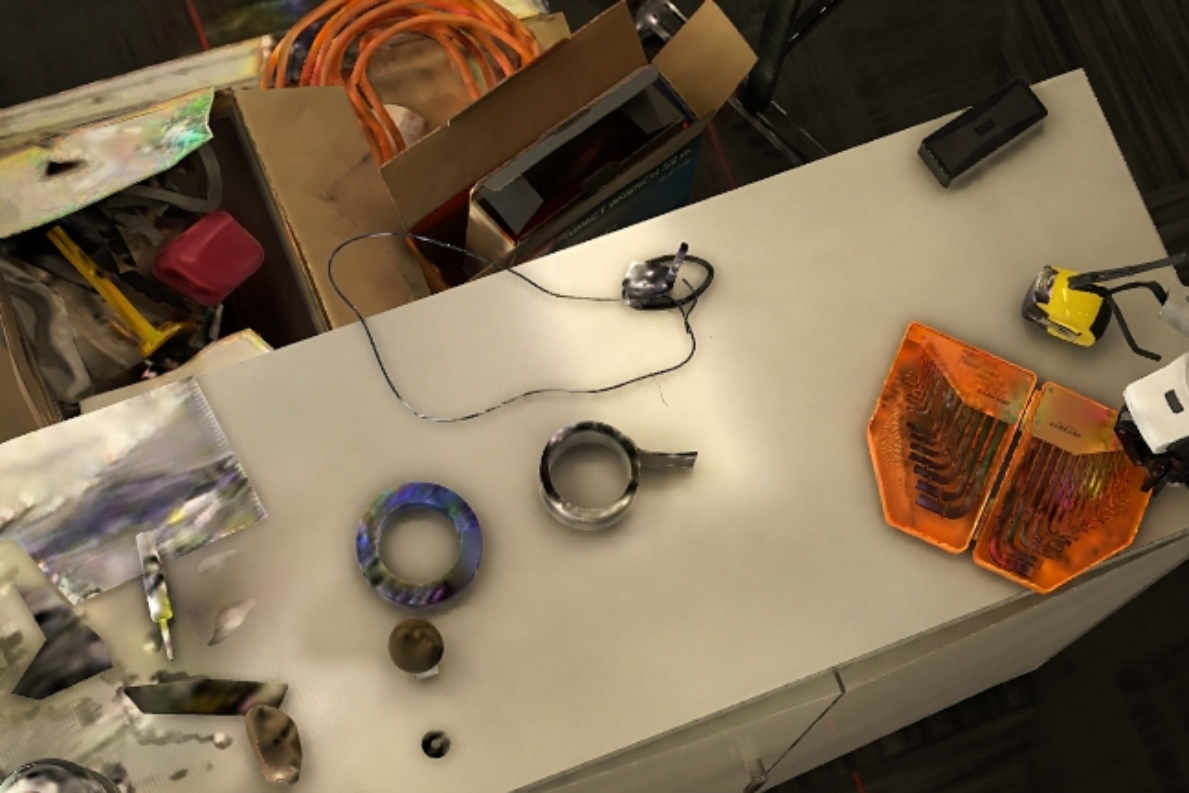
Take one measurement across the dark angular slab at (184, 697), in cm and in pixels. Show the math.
Real span ≈ 13.5 cm
Opposite edges: (130, 697), (284, 697)
Apparent span = 284 − 130 = 154 px
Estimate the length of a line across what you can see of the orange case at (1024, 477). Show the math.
Real span ≈ 26.8 cm
Opposite edges: (875, 409), (1137, 529)
Apparent span = √((1137 − 875)² + (529 − 409)²) = 288 px
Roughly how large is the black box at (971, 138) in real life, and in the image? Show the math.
Real span ≈ 12.7 cm
Opposite edges: (928, 168), (1036, 96)
Apparent span = √((1036 − 928)² + (168 − 96)²) = 130 px
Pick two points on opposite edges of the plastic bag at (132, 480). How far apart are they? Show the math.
Real span ≈ 21.4 cm
Opposite edges: (5, 539), (226, 438)
Apparent span = √((226 − 5)² + (539 − 438)²) = 243 px
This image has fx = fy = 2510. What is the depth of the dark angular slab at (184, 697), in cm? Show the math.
Distance from the camera = focal length × real span / apparent span = 2510 × 13.5 / 154 = 220.0 cm
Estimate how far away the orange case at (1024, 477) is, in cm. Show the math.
Distance from the camera = focal length × real span / apparent span = 2510 × 26.8 / 288 = 233.6 cm
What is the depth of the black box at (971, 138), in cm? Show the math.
Distance from the camera = focal length × real span / apparent span = 2510 × 12.7 / 130 = 245.2 cm
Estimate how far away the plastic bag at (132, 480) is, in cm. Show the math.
Distance from the camera = focal length × real span / apparent span = 2510 × 21.4 / 243 = 221.0 cm
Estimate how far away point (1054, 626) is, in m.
2.747
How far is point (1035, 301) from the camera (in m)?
2.319
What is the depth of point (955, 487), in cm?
233.7
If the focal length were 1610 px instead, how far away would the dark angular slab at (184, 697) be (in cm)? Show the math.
Distance from the camera = focal length × real span / apparent span = 1610 × 13.5 / 154 = 141.1 cm
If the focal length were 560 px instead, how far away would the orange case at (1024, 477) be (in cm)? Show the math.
Distance from the camera = focal length × real span / apparent span = 560 × 26.8 / 288 = 52.1 cm
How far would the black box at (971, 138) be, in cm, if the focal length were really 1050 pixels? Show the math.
Distance from the camera = focal length × real span / apparent span = 1050 × 12.7 / 130 = 102.6 cm
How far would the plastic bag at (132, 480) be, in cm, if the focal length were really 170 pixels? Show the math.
Distance from the camera = focal length × real span / apparent span = 170 × 21.4 / 243 = 15.0 cm
